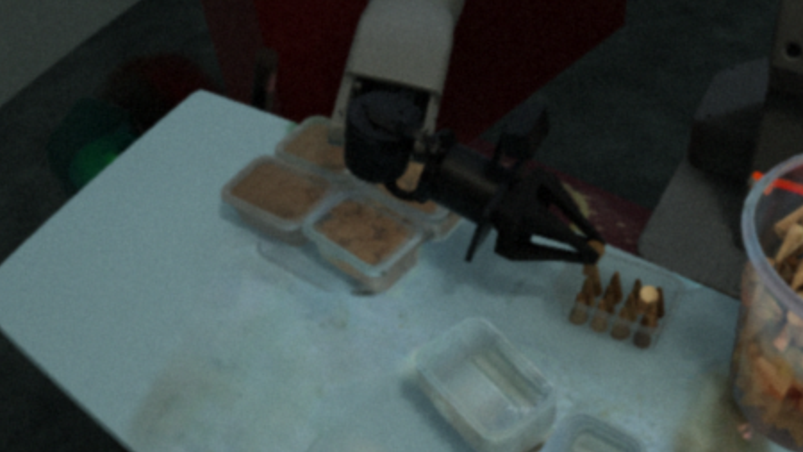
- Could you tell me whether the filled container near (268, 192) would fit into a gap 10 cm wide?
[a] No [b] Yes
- b
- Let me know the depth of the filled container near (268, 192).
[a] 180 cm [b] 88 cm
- b
